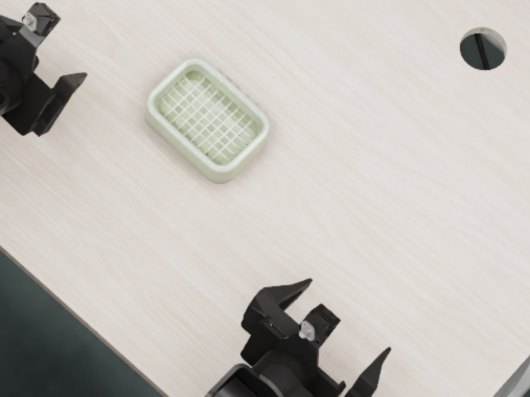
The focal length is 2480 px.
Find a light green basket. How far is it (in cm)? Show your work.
Location: (200, 65)
Endpoints: (163, 79), (251, 160)
Apparent size = √((251 − 163)² + (160 − 79)²) = 120 px
Real size ≈ 12.6 cm
Depth = focal length × real size / apparent size = 2480 × 12.6 / 120 = 260.4 cm
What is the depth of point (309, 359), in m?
2.357
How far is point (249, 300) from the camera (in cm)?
254.8
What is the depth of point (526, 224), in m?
2.572
